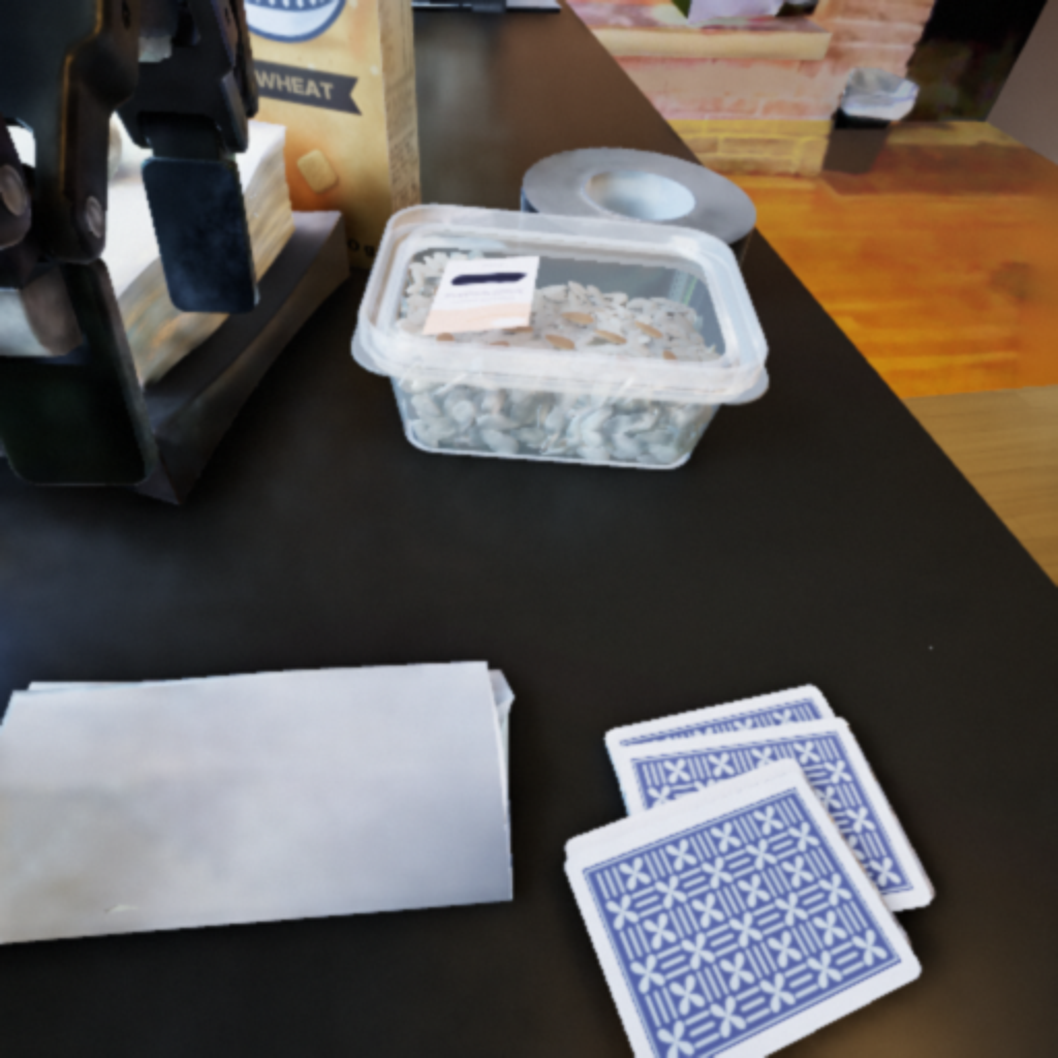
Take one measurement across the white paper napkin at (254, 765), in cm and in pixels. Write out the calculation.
Actual span ≈ 8.0 cm
Opposite edges: (250, 674), (262, 921)
Span in pixels = √((262 − 250)² + (921 − 674)²) = 247 px
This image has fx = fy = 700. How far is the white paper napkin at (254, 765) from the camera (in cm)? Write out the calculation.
Depth = focal length × actual span / span in pixels = 700 × 8.0 / 247 = 22.7 cm
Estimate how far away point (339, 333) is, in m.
0.405
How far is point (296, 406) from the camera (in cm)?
35.9
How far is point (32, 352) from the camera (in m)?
0.095
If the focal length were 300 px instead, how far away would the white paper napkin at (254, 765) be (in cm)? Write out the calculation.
Depth = focal length × actual span / span in pixels = 300 × 8.0 / 247 = 9.7 cm
